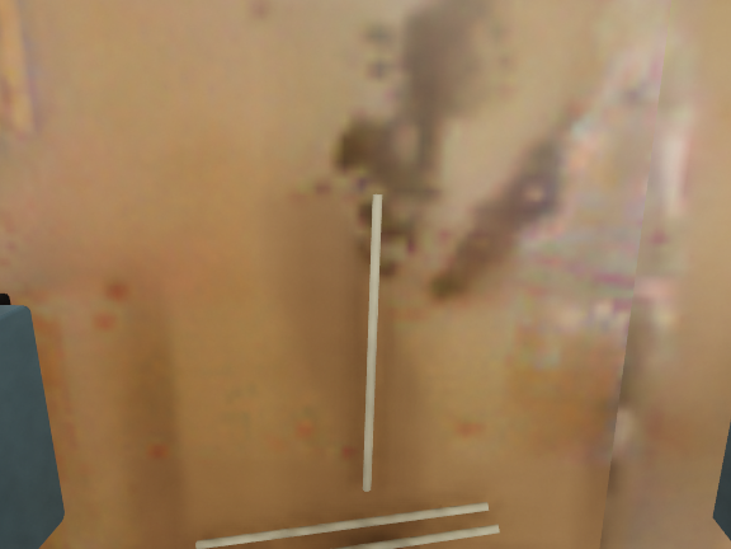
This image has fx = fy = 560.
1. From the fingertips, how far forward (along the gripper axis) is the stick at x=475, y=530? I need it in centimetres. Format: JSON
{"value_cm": 4.0}
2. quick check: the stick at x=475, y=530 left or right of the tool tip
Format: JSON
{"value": "right"}
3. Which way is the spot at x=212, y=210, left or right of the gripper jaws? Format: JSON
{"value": "left"}
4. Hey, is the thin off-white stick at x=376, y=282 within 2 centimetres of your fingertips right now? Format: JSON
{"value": false}
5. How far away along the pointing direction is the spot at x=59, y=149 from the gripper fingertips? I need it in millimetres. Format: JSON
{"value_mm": 44}
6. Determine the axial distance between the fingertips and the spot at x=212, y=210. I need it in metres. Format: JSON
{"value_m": 0.044}
